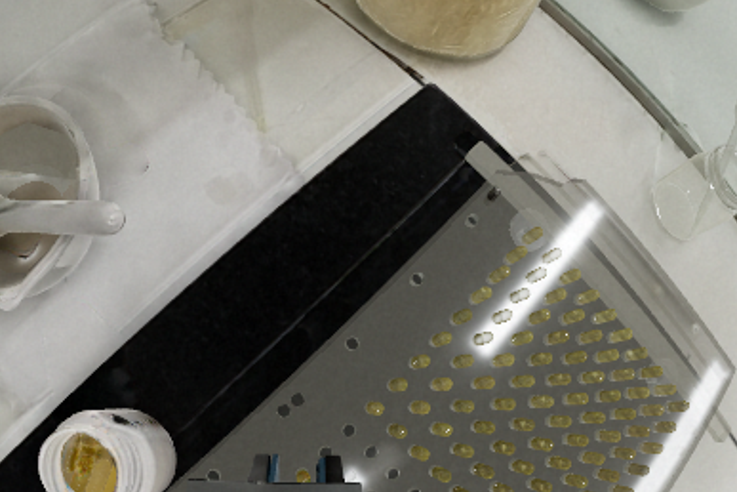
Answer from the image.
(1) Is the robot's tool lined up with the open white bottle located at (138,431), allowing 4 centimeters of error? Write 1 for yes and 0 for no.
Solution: 0
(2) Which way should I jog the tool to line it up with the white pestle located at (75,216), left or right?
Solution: Left.
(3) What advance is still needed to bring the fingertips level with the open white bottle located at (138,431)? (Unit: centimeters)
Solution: 2.8 centimeters.
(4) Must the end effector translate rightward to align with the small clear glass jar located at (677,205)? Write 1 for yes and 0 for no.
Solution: 1
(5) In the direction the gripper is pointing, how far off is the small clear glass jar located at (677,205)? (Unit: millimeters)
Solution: 136 millimeters.
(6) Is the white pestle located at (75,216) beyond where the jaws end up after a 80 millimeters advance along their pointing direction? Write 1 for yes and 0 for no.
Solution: 0
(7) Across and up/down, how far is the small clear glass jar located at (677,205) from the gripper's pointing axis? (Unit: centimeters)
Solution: Right 27.4 centimeters, then up 11.3 centimeters.
